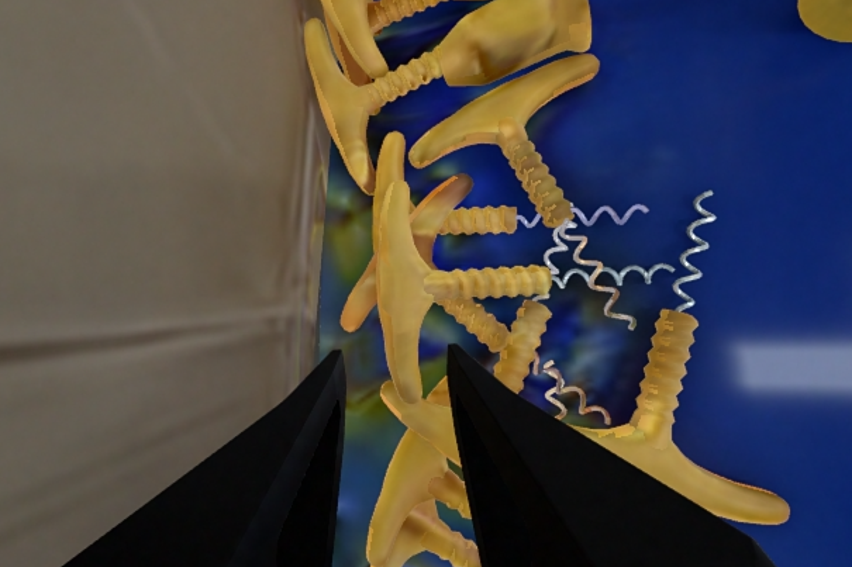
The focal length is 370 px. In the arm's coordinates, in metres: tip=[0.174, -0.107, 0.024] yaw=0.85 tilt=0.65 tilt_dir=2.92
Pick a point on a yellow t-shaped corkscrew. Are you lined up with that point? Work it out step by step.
Yellow t-shaped corkscrew: at (396, 293)
Where the gripper would land if it went straight down: (411, 353)
Offset right in the picture: about -0.004 m
Offset up in the picture: about 0.021 m
Picture right, in the arm's axes = (cos(yaw), sin(yaw)) = (cos(0.85), sin(0.85)) = (0.660, 0.751)
Picture up, in the arm's axes = (-sin(yaw), cos(yaw)) = (-0.751, 0.660)
Move = offset right * picture right + offset up * picture up = -0.004 * (0.660, 0.751) + 0.021 * (-0.751, 0.660) = (-0.018, 0.011) m
New position = tip + move = (0.174, -0.107) + (-0.018, 0.011) = (0.156, -0.096) m
Length of the move = sqrt((-0.018)^2 + 0.011^2) = 0.021 m
Lined up (within 0.02 m)? 0.021 >= 0.02, so no
